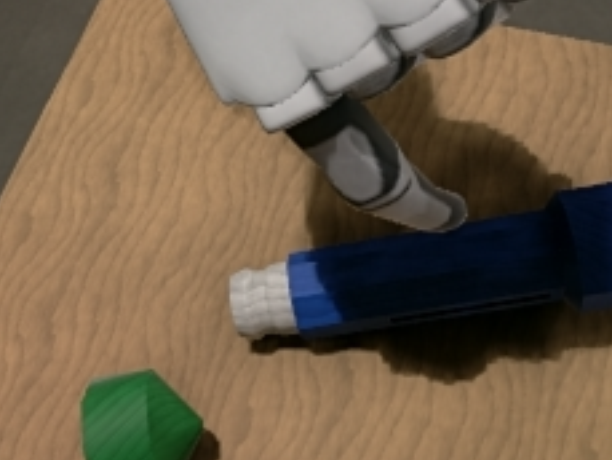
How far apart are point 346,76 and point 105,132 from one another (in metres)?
0.20

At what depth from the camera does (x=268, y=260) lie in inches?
14.00

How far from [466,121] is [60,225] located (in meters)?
0.16

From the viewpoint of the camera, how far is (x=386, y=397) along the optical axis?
0.33 meters

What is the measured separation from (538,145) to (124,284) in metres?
0.16

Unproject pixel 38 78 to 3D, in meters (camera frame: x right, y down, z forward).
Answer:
(-0.373, -0.211, 1.348)

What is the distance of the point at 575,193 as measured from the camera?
0.32 metres

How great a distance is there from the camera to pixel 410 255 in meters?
0.32

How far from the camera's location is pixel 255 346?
34.3cm

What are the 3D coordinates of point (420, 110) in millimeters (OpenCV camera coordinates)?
(43, -44, 373)

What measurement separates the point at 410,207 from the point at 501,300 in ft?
0.27

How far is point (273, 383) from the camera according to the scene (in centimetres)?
33.7

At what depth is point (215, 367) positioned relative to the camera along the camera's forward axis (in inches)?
13.44

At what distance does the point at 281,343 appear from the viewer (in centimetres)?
34.2

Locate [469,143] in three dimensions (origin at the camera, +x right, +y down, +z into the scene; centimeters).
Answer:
(5.9, -3.2, 36.5)

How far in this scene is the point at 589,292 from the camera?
31.0 centimetres
